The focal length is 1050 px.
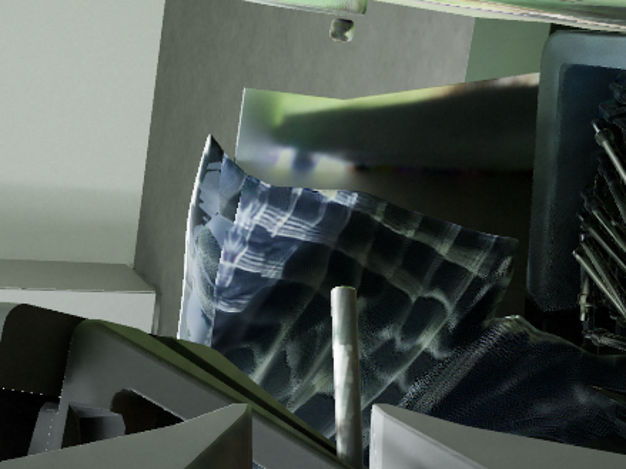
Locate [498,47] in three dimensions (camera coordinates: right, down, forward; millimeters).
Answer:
(145, -146, 827)

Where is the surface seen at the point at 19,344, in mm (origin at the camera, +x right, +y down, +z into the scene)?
(-68, 25, 242)

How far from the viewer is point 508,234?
25.76 inches

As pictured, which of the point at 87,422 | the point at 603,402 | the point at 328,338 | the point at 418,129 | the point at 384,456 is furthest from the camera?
the point at 418,129

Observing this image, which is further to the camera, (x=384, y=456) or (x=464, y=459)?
(x=384, y=456)

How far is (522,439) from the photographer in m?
0.102

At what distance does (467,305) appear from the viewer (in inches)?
22.02

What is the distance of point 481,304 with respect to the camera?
56.0cm

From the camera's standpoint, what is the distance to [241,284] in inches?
22.75

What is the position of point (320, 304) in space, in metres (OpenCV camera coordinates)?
(0.004, 0.039, 0.592)

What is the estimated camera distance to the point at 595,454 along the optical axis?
0.091 meters

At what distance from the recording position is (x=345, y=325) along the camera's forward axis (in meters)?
0.241

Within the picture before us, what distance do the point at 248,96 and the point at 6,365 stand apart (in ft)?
1.113

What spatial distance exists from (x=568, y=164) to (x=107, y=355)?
365mm

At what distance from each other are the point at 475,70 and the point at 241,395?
64.5 centimetres

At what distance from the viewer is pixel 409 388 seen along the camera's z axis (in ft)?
1.719

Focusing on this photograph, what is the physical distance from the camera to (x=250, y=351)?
0.591 m

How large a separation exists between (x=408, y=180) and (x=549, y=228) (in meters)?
0.092

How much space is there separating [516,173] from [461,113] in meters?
0.057

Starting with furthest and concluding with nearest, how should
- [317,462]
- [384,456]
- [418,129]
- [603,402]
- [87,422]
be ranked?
[418,129]
[603,402]
[87,422]
[317,462]
[384,456]

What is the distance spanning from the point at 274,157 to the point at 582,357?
19.4cm

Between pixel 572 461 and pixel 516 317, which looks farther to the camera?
pixel 516 317

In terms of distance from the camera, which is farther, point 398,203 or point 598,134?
point 398,203
